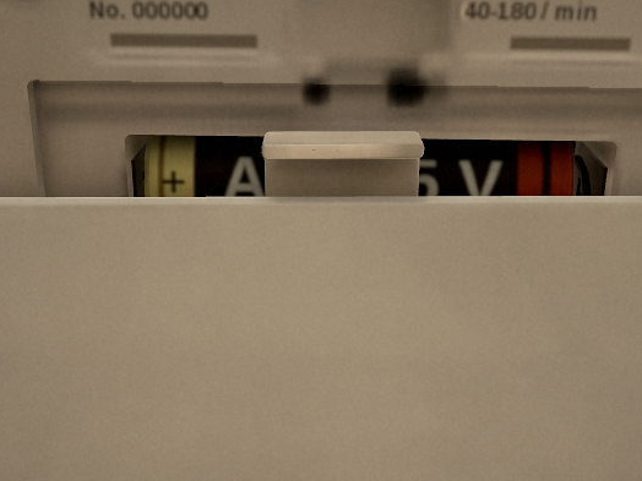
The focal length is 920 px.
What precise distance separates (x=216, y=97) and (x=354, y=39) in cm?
1.6

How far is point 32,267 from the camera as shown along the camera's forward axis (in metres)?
0.072

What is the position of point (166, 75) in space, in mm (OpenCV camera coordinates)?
(-16, -17, 97)

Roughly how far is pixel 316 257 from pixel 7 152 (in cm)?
4.5

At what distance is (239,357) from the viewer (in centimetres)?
7.5

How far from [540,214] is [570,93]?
0.032 metres

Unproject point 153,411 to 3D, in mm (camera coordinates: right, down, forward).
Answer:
(-14, 14, 76)

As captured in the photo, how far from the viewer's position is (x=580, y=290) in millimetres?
73

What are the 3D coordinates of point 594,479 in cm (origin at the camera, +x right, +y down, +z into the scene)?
(2.4, 2.1, 7.9)

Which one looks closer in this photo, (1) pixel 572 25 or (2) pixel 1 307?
(2) pixel 1 307

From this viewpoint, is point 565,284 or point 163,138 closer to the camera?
point 565,284

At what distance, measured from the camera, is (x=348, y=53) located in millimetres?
95

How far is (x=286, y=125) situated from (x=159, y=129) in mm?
14

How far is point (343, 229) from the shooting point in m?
0.071

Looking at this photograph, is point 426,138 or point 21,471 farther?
point 426,138

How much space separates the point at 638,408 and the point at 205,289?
1.47 inches

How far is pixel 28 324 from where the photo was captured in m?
0.074

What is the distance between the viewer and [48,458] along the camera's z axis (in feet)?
0.256

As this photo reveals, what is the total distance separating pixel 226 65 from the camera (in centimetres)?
9.6

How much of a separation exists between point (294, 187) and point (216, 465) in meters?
0.025

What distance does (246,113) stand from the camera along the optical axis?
100mm
